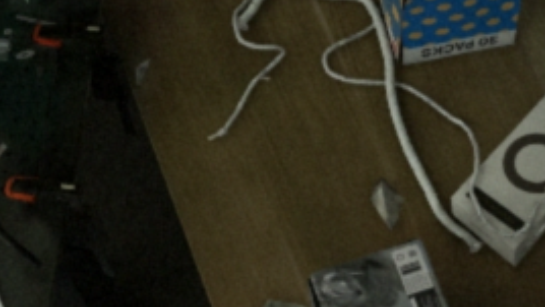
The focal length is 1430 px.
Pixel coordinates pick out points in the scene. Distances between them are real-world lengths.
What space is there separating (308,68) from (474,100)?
242 millimetres

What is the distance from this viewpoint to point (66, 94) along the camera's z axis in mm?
1939

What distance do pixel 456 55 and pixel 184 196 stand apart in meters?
0.435

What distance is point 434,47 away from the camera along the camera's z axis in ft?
6.551

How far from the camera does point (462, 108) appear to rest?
1987 millimetres

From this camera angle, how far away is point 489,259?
1.884 meters

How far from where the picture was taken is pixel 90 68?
6.425 feet

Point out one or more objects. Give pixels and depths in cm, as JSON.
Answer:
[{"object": "thick white rope", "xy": [397, 125], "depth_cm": 196.6}]

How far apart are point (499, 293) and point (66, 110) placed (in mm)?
625

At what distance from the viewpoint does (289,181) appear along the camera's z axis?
1958 millimetres

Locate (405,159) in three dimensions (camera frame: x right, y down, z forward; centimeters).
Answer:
(18.3, 0.8, 195.9)

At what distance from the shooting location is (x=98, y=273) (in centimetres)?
247.6

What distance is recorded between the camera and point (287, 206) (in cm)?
194.2

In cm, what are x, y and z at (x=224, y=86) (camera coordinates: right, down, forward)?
(-6.7, -9.5, 203.3)

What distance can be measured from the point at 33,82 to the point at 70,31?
0.275 ft
